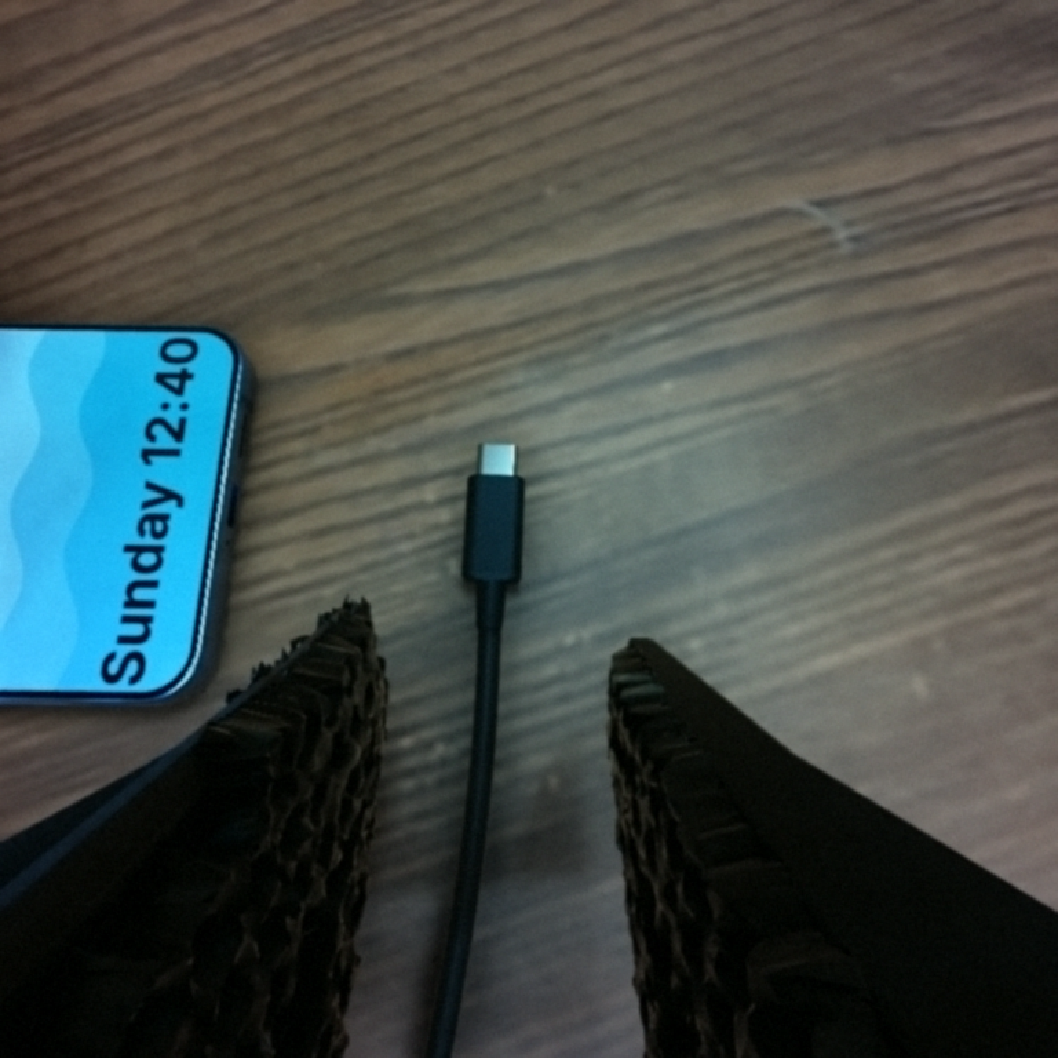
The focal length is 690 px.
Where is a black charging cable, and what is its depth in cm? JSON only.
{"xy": [463, 930], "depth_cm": 11.2}
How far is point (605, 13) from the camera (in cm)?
17.8
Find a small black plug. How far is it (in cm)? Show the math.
Position in the image: (500, 482)
Opposite edges: (488, 629), (498, 443)
Apparent span = sqrt((498 - 488)^2 + (629 - 443)^2) = 186 px
Physical span ≈ 3.7 cm
Depth = focal length * physical span / apparent span = 690 * 3.7 / 186 = 13.7 cm
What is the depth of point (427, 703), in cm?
12.9
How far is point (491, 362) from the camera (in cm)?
14.9
